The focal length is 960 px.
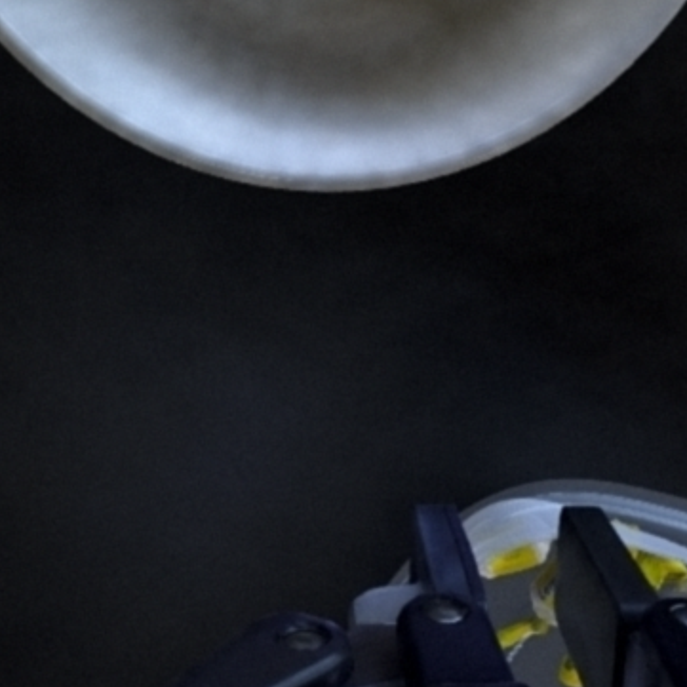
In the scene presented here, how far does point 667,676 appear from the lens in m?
0.110

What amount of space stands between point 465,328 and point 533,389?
28 millimetres

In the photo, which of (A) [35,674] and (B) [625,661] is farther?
(A) [35,674]

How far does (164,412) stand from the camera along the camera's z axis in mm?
276

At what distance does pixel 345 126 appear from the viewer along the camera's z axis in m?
0.216

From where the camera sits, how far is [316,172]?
7.34 inches

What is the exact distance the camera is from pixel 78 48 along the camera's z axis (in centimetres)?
19.4

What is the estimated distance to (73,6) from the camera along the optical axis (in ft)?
0.678

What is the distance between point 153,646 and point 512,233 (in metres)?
0.166

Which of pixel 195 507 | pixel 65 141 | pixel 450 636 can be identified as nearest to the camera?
pixel 450 636

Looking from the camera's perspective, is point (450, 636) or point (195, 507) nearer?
point (450, 636)

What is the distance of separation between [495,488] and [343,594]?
0.188ft

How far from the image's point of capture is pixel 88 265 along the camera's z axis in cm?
26.6

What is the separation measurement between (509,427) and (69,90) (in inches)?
6.22

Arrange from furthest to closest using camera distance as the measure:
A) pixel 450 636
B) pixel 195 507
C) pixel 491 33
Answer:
pixel 195 507
pixel 491 33
pixel 450 636

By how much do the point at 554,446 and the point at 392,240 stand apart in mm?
78

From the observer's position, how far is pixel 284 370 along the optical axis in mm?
274

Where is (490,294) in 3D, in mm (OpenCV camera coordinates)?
(41, -14, 272)

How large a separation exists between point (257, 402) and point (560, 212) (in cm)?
10.0

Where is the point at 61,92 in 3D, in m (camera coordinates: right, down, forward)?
(-0.052, -0.046, 0.181)

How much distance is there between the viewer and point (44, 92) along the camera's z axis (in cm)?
25.6

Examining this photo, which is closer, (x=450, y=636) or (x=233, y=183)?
(x=450, y=636)

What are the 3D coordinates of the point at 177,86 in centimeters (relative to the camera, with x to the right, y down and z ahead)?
(-3.6, -5.6, 21.4)
